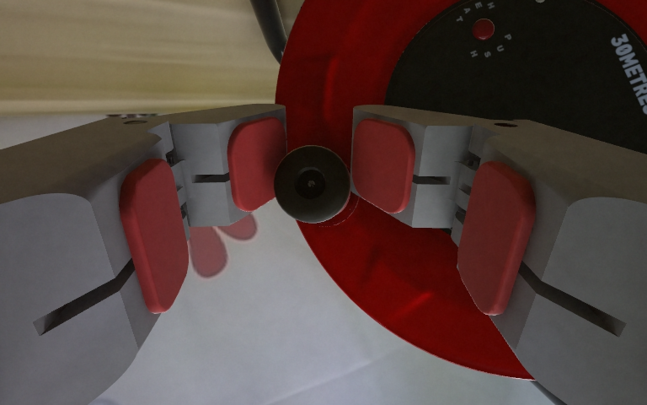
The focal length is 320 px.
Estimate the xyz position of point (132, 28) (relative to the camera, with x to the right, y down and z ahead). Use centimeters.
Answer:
(-14.9, -13.6, 24.7)

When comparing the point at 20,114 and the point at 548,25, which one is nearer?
the point at 548,25

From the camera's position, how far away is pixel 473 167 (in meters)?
0.092

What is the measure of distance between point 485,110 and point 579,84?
0.045m

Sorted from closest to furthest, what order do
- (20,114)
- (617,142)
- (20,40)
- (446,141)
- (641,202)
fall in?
(641,202) → (446,141) → (617,142) → (20,40) → (20,114)

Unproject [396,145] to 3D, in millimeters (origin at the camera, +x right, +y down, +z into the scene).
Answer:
(23, -18, 101)

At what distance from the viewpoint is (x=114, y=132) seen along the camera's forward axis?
74mm

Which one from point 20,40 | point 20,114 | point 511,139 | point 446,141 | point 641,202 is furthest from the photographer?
point 20,114

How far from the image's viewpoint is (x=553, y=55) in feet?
0.502

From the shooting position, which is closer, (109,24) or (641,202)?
(641,202)

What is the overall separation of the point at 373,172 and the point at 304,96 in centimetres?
6.2

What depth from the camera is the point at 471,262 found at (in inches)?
2.89

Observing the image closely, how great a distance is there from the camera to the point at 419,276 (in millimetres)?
148

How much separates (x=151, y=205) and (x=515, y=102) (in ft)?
0.540

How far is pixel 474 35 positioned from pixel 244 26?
0.203m

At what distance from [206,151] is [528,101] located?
15.0 cm

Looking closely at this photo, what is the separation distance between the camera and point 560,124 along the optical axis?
15.2 centimetres

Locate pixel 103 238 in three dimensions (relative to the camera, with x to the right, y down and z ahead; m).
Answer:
(-0.035, 0.006, 0.050)

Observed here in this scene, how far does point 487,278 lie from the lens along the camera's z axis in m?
0.066

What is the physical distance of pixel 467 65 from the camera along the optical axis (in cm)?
15.7

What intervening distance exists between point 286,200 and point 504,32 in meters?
0.139

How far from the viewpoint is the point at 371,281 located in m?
0.147

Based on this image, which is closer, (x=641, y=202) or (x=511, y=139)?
(x=641, y=202)
